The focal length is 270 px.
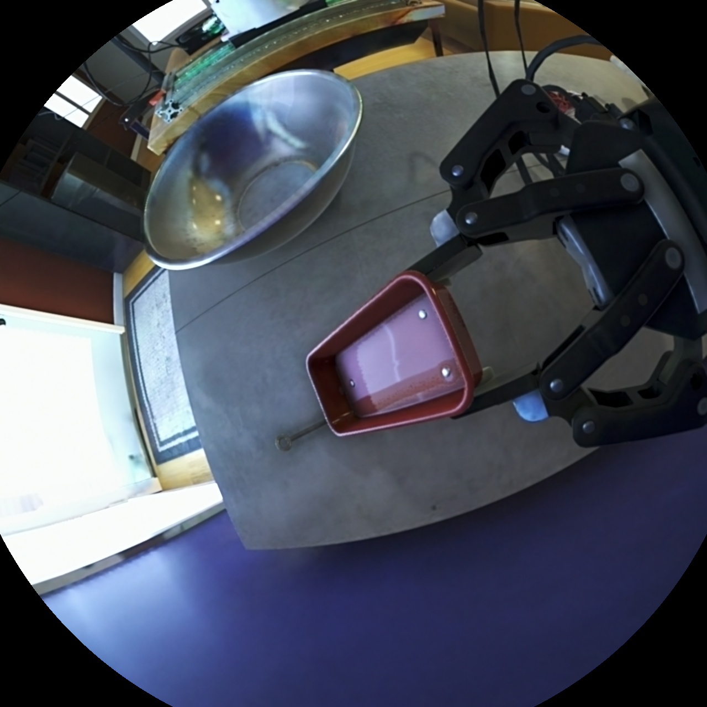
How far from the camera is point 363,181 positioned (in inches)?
7.62

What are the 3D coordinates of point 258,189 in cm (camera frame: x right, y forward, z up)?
(-9.2, 22.0, 15.7)

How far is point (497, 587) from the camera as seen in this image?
9.3cm

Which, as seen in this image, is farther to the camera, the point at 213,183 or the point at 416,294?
the point at 213,183

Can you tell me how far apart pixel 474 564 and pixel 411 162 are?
297 millimetres

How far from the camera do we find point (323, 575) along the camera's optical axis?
0.172 metres

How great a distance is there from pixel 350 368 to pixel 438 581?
147 mm

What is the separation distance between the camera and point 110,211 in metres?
0.971

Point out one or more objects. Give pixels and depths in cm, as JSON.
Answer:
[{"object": "steel mixing bowl", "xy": [286, 141], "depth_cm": 20.5}, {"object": "red toy trailer", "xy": [435, 375], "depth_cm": 10.8}]

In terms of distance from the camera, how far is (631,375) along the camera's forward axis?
5.10 inches

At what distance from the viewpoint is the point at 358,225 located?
0.191 m

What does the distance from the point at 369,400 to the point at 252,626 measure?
0.605 feet

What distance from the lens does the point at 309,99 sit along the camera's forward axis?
0.163 m

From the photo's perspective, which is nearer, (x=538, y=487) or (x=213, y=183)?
(x=538, y=487)

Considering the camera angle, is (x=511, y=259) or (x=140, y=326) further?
(x=140, y=326)

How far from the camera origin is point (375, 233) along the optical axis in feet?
0.615

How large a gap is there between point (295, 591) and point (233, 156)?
397 millimetres

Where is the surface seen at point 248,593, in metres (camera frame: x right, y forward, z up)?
(-0.090, 0.158, -0.206)
